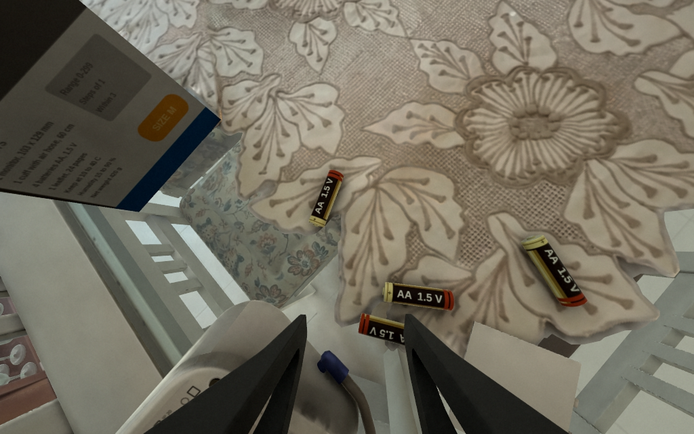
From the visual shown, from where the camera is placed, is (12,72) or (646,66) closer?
(12,72)

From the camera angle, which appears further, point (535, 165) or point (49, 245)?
point (49, 245)

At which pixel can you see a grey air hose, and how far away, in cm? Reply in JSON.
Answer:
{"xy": [360, 401], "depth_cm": 14.3}

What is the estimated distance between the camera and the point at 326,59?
8.37 inches

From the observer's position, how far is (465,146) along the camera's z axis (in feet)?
0.583

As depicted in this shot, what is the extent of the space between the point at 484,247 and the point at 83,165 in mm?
315

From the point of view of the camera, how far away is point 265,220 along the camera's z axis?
0.189m

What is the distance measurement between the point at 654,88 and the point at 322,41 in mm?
292

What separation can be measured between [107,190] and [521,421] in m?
0.288

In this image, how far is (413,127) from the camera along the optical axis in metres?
0.187

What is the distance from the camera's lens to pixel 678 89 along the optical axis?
16.4 cm

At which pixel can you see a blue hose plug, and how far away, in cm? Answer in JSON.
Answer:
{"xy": [334, 370], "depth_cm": 14.4}

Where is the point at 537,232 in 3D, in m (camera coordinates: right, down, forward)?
(0.147, 0.012, 0.158)

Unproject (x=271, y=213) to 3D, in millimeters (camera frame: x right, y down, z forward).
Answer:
(-70, -3, 189)

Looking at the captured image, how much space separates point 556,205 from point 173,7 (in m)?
0.464

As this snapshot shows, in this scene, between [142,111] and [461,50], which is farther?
[461,50]

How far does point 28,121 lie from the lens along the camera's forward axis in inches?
4.92

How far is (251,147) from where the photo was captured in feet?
0.673

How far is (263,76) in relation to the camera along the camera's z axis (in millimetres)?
219
